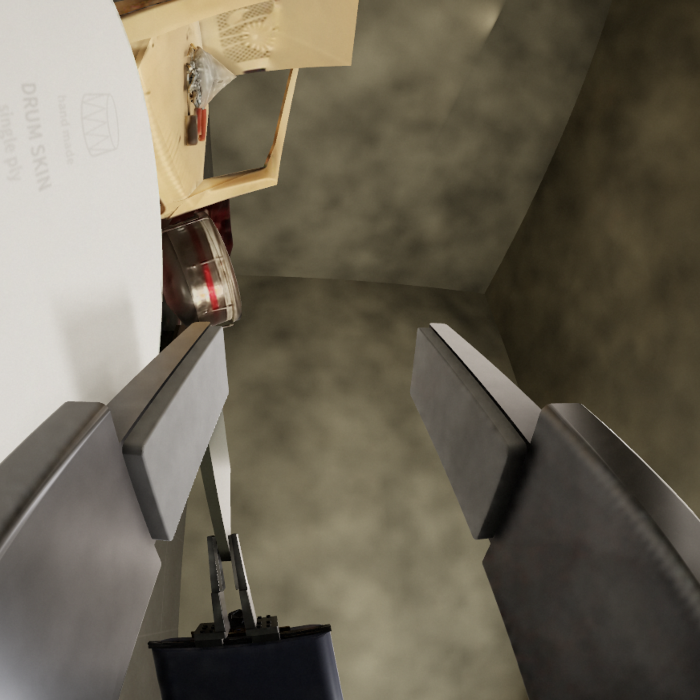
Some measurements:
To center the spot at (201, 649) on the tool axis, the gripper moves 4 inches left and 11 inches down.
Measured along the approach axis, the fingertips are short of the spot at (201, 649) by 2 inches.
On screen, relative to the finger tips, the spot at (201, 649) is lower.
